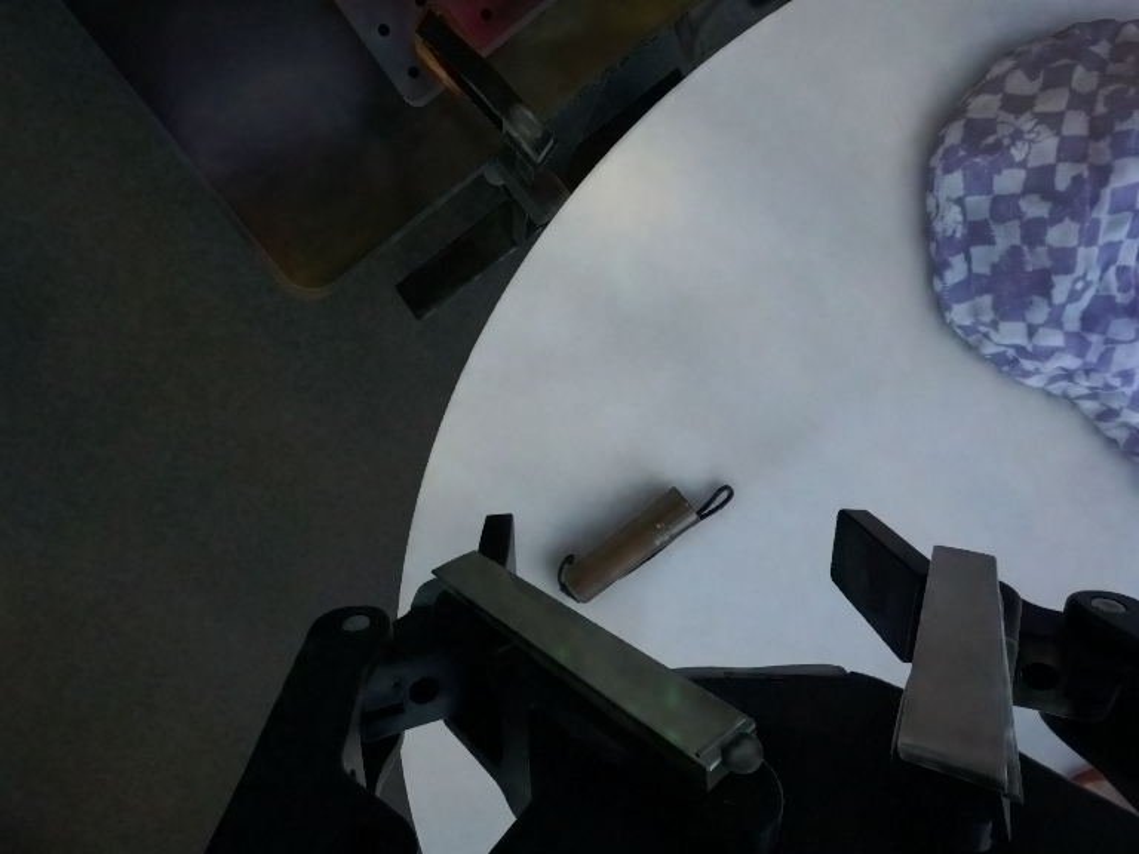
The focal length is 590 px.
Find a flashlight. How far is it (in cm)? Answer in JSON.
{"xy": [608, 556], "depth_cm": 36.3}
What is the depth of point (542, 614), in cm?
9.3
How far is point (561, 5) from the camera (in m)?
0.333
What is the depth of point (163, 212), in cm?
101.5
